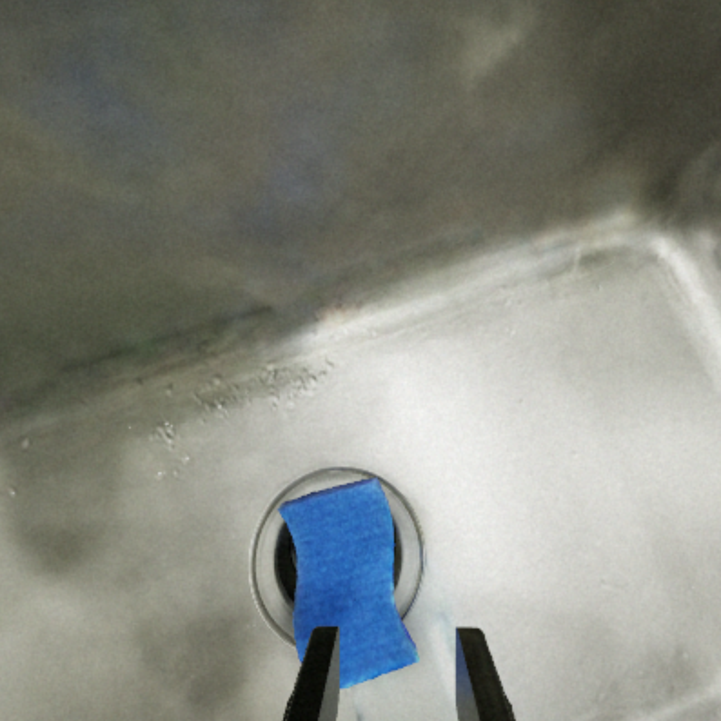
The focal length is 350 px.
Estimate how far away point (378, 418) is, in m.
0.257
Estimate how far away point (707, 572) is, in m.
0.241
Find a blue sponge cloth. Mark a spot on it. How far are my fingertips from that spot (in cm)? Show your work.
Where the fingertips would meet: pixel (396, 657), depth ≈ 9.5 cm
Blue sponge cloth: pixel (342, 542), depth ≈ 22.4 cm
Ahead = object depth - fingertip depth = 22.4 - 9.5 = 12.9 cm
Right of the fingertips ≈ -3.3 cm
Down from the fingertips ≈ 3.0 cm
Straight-line distance = sqrt(ahead^2 + right^2 + down^2) = sqrt(12.9^2 + (-3.3)^2 + 3.0^2) = 13.6 cm
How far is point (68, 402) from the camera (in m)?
0.237
